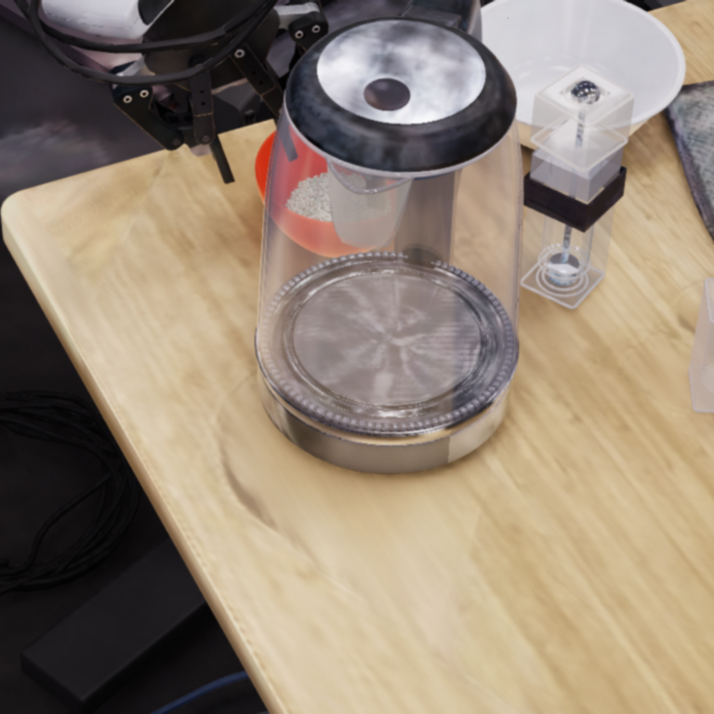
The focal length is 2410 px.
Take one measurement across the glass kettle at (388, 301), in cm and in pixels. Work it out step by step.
Actual span ≈ 27.0 cm
Endpoints: (383, 473), (397, 15)
Span in the image = √((397 - 383)² + (473 - 15)²) = 458 px
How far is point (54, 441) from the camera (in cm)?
242.7
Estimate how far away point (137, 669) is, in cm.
218.7
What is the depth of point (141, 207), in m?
1.586
